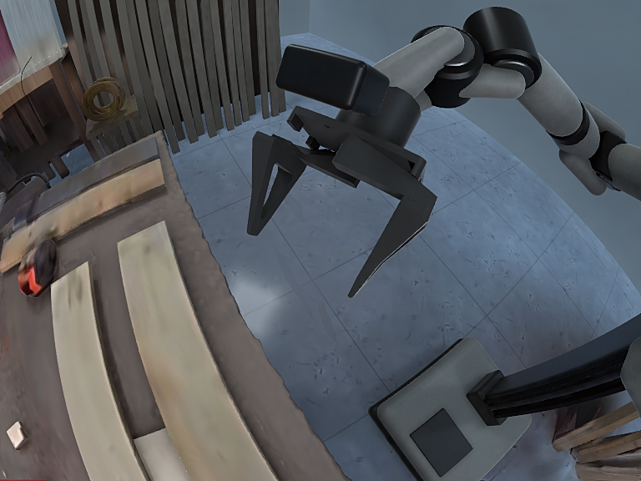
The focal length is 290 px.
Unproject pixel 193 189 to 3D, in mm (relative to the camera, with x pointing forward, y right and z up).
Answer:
(1569, -739, 298)

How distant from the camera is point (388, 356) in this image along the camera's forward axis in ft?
3.620

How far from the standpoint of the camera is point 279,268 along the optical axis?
1.311 meters

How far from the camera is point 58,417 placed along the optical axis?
8.26 inches

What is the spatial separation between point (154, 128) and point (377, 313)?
179.7cm

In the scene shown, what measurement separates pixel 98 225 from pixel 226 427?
1.206 ft

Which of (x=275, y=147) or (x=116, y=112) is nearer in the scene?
(x=275, y=147)

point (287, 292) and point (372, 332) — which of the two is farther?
point (287, 292)

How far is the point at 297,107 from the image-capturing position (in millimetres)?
193

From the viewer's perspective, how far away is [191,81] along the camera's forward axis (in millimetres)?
1580

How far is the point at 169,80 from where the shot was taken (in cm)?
152.3

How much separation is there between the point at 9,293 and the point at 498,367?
63.72 inches

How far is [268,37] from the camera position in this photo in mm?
1551

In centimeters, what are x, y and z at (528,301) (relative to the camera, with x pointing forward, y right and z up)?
(125.3, 110.4, -32.1)

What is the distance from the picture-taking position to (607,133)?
0.789 feet

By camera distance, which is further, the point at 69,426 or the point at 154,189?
the point at 154,189

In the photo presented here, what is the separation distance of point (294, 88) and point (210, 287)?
0.275 metres
